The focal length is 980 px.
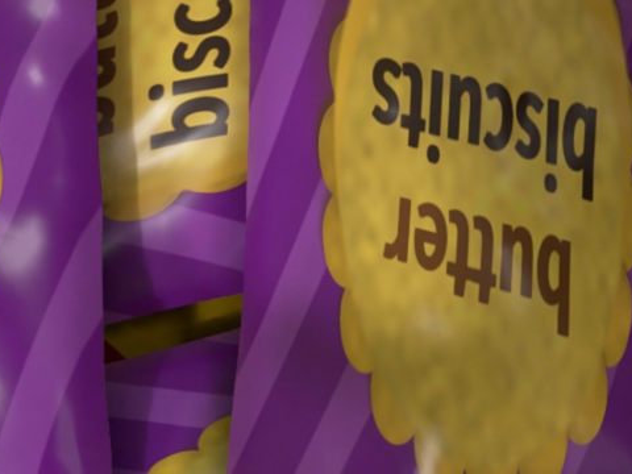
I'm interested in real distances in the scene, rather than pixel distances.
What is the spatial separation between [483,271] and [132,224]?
59 mm

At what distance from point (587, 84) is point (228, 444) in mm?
75

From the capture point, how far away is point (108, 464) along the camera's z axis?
0.470ft

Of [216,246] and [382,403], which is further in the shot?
[216,246]

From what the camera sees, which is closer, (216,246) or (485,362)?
(485,362)

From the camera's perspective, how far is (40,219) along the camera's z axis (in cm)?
13.8

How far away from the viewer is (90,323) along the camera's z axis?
141 millimetres

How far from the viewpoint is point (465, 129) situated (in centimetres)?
13.0

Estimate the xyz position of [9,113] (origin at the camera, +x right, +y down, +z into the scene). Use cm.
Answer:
(-4.2, -1.7, 13.5)

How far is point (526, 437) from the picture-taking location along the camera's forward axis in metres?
0.126

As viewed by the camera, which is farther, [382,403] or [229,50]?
[229,50]

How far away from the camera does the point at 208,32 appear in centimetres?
15.0

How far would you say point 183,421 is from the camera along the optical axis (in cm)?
15.3

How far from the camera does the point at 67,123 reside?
0.453 feet

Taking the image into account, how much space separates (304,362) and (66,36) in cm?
5.7

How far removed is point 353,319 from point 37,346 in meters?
0.044

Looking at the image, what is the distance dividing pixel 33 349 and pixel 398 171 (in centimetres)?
5.6

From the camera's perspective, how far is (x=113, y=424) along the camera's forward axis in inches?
6.12

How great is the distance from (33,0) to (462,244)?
0.068 metres

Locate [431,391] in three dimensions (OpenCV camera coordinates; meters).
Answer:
(0.015, 0.020, 0.127)

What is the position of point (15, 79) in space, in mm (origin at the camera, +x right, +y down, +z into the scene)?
(-41, -22, 135)
